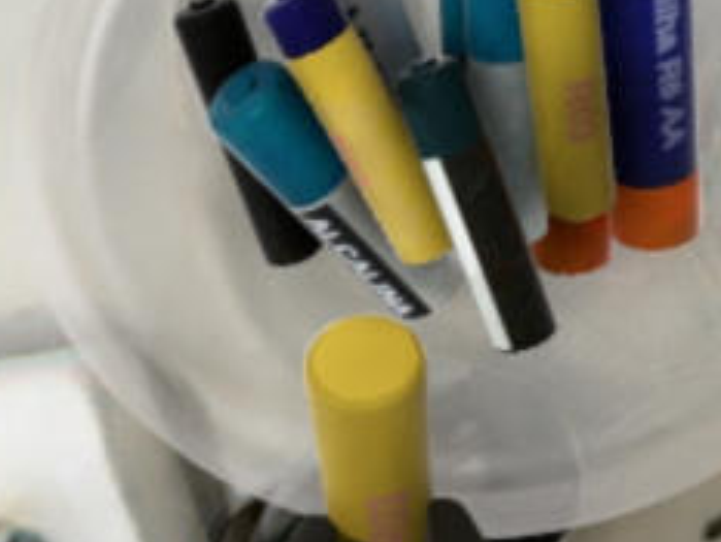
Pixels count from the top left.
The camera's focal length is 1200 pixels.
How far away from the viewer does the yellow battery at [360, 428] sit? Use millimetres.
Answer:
93
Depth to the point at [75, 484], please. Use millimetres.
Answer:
174
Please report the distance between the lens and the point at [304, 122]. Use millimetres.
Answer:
158
